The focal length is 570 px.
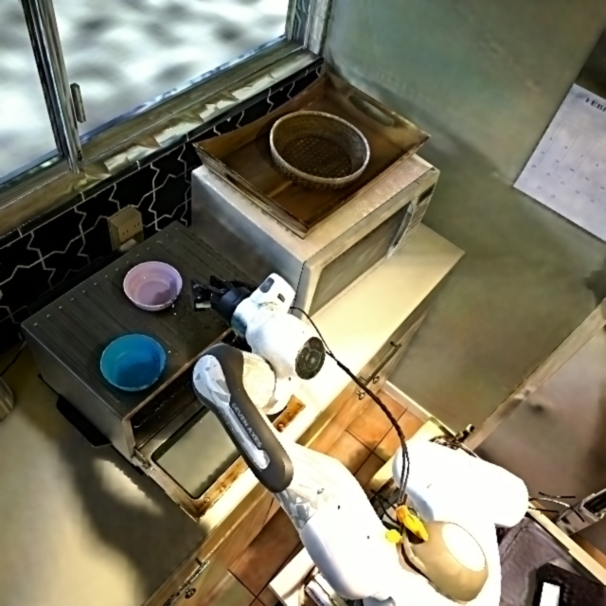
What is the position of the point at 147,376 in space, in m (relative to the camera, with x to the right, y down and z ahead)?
(-0.296, 0.140, 1.081)

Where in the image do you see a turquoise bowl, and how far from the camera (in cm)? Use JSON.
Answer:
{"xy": [119, 360], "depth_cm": 109.1}

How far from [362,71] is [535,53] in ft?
1.64

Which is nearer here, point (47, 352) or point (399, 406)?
point (47, 352)

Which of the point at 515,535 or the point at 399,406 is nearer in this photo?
the point at 515,535

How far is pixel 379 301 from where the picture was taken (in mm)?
1607

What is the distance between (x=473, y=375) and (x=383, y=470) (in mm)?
760

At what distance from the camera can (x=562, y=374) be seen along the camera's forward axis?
72.02 inches

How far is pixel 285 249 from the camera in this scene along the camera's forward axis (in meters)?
1.27

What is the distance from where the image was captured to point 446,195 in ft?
5.56

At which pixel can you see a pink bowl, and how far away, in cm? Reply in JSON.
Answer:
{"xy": [166, 284], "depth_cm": 121.1}

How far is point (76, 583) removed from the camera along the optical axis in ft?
3.58

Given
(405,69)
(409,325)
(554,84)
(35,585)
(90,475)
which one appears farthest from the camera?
(409,325)

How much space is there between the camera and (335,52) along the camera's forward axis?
165.2cm

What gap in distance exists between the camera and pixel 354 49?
1605 mm

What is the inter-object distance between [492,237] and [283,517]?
1.26 metres

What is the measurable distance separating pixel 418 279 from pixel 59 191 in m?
0.99

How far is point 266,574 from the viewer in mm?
2006

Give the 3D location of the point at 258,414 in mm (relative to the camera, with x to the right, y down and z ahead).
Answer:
(-64, 163, 831)

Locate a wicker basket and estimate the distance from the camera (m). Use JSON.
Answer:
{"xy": [339, 162], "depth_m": 1.438}
